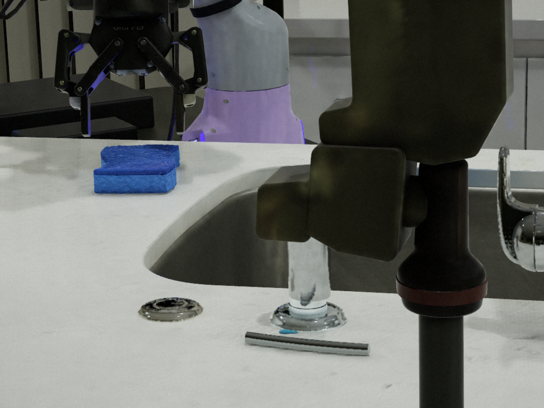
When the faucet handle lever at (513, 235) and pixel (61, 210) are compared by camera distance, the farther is pixel (61, 210).
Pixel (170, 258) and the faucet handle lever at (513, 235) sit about 0.40 m from each other.
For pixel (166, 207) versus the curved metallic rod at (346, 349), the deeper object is pixel (166, 207).
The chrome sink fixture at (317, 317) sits 1.02 m from the camera.
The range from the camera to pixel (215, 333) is 1.02 m.
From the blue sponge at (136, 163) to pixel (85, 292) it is 0.33 m.
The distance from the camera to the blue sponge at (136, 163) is 1.43 m.
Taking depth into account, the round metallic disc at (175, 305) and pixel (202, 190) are 0.37 m apart.
